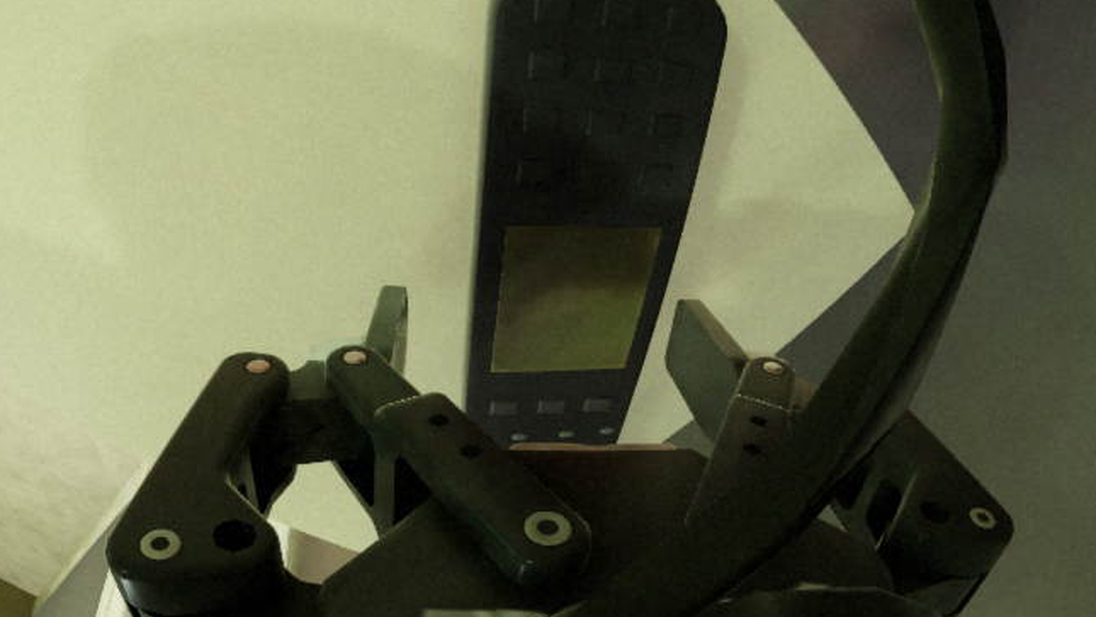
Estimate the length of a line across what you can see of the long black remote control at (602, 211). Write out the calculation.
Real size ≈ 5.2 cm
Edges: (472, 202), (686, 217)
Size in the image = √((686 - 472)² + (217 - 202)²) = 215 px
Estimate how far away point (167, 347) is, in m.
0.178
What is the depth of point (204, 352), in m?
0.180
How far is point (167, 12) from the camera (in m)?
0.127
